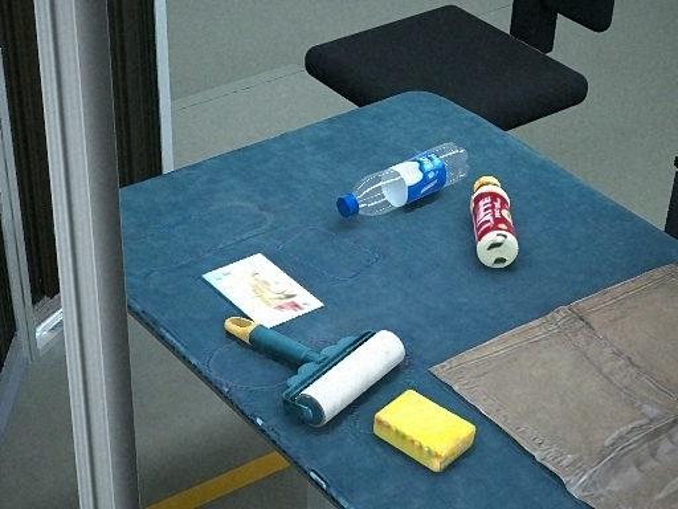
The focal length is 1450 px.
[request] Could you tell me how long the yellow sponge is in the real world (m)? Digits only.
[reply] 0.10
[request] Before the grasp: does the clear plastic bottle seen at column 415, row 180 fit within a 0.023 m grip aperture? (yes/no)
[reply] No
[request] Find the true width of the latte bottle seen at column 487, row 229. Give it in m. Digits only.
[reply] 0.05
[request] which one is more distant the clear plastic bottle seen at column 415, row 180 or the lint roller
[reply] clear plastic bottle
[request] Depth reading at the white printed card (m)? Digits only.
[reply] 1.89
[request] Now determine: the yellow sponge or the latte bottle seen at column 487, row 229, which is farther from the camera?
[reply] latte bottle
